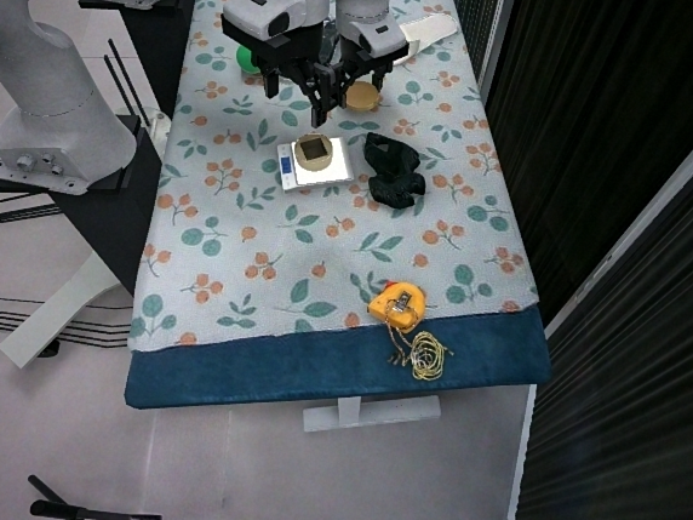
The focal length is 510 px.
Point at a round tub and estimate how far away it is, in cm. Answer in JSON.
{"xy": [315, 152], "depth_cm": 91.0}
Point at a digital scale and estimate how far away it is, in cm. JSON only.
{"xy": [338, 172], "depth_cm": 89.7}
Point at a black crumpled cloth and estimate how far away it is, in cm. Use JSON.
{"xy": [390, 184], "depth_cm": 88.9}
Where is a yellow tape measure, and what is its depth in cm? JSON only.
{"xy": [406, 310], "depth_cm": 74.4}
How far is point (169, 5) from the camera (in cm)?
111.8
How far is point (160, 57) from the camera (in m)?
1.249
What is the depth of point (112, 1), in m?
1.111
